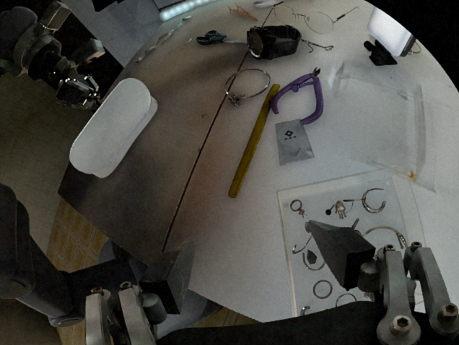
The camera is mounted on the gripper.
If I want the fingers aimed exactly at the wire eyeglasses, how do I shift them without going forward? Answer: 5.3 inches to the right, 10.7 inches up
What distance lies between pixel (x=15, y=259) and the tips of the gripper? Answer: roughly 16.6 inches
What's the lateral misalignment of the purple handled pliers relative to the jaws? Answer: 2.9 inches to the right
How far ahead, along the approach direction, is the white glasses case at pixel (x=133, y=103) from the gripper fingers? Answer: roughly 5.6 inches
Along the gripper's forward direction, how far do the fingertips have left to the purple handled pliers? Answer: roughly 3.6 inches
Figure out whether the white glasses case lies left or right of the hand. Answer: left
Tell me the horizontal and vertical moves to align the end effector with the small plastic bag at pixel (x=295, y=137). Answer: 2.2 inches to the right, 2.7 inches up
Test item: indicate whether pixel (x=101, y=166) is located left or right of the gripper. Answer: left
